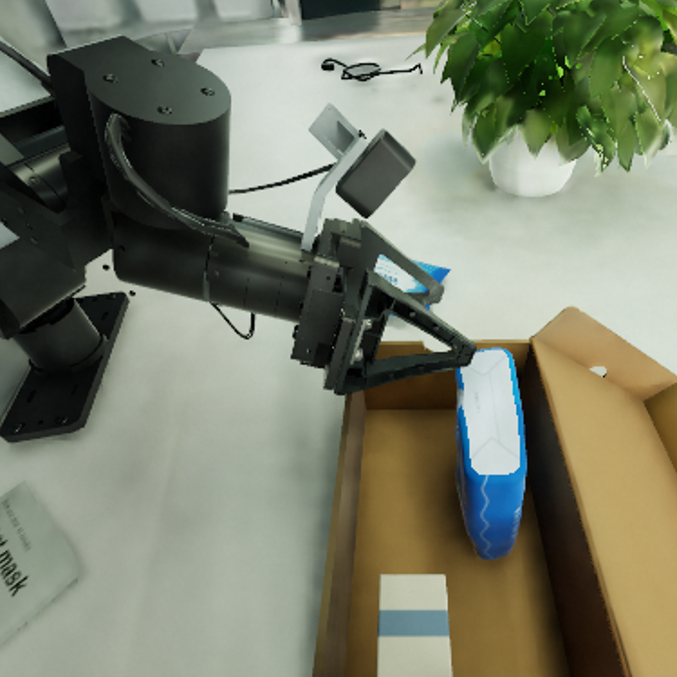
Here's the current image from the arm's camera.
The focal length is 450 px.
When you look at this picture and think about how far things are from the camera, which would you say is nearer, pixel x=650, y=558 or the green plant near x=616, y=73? pixel x=650, y=558
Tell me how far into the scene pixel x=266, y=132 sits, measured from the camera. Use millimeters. about 976 mm
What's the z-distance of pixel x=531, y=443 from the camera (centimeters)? about 34.4 cm
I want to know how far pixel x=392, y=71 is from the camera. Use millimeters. about 1205 mm
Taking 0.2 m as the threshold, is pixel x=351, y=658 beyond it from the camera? yes
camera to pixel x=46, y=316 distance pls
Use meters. about 0.465 m
